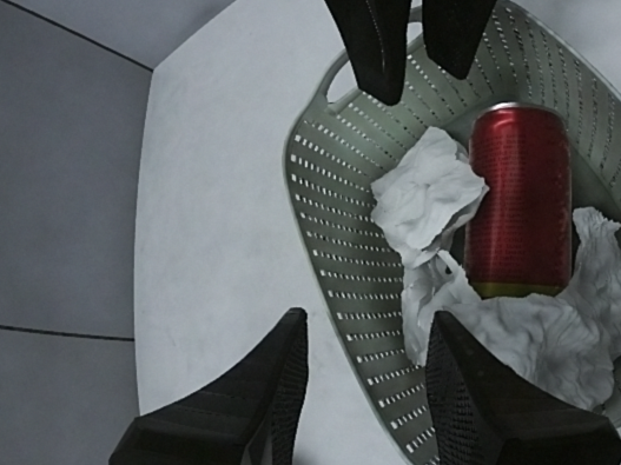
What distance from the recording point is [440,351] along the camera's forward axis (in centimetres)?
10.4

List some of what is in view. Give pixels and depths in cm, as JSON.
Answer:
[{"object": "white waste paper", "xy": [403, 213], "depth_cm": 23.1}]

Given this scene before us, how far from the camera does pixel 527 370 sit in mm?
138

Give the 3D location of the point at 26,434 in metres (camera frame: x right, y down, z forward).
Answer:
(-0.299, 0.206, 0.331)

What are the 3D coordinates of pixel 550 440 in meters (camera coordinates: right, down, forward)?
(0.034, 0.031, 0.049)

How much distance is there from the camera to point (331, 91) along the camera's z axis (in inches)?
13.53

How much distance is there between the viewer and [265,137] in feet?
1.261

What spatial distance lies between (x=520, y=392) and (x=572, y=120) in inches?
7.19

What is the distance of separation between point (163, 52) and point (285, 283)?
0.433 metres

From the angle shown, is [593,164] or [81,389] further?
[81,389]

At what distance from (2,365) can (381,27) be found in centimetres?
45.0

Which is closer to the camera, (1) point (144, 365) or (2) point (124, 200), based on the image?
(1) point (144, 365)

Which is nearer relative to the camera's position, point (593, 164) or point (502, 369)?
point (502, 369)

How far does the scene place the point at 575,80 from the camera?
154mm

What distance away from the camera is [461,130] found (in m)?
0.260

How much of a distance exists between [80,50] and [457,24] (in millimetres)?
550

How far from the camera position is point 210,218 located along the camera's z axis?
413 mm

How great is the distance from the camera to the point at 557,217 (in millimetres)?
171
